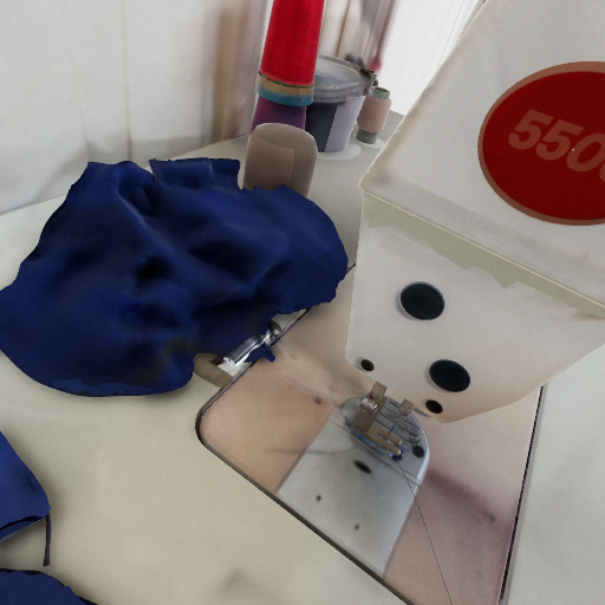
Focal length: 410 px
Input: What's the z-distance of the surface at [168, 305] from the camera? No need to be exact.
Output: 25 cm
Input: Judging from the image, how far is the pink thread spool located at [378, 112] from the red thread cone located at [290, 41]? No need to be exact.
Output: 20 cm
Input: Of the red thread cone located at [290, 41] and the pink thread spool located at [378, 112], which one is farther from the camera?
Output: the pink thread spool
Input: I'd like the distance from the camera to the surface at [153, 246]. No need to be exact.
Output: 26 cm
